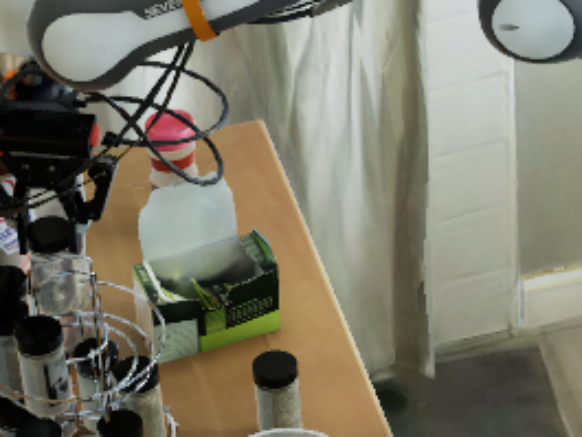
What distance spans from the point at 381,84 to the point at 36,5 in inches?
56.51

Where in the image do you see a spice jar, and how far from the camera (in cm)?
(45, 435), 293.0 cm

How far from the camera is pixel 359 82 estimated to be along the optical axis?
407.0 cm

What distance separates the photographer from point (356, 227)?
4203mm

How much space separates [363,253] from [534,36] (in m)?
1.665

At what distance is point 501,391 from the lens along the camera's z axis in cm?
444.8

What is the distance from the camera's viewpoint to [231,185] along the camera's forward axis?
133.94 inches

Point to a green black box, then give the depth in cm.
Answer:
(198, 227), 317.0 cm

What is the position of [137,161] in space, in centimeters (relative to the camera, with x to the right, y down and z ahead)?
(-17.0, -6.3, 345.0)

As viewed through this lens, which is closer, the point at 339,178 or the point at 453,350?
the point at 339,178

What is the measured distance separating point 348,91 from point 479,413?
0.592m

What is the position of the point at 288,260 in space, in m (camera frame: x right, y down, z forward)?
(-0.002, 0.044, 3.290)

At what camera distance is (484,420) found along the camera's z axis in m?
4.402

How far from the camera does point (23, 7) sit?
2770mm

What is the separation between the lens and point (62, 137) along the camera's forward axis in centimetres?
276.5

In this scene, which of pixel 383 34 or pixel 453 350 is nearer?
pixel 383 34

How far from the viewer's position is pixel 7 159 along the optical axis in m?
2.890

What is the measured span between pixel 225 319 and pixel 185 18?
0.569 m
